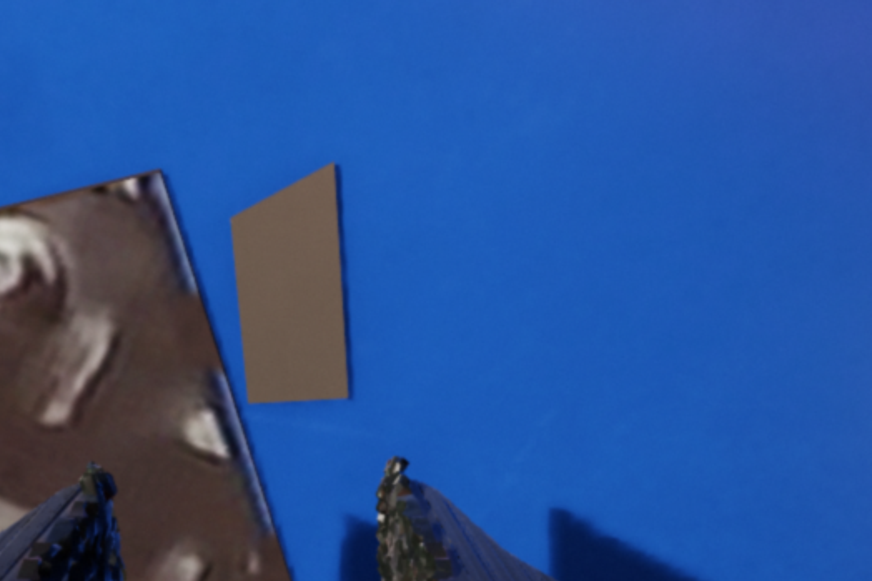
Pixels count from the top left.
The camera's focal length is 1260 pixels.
### How wide is the flat four-sided plate from the gripper's point of view?
0.6 in

### Please tell me the depth of the flat four-sided plate as seen from the camera.
7.8 in

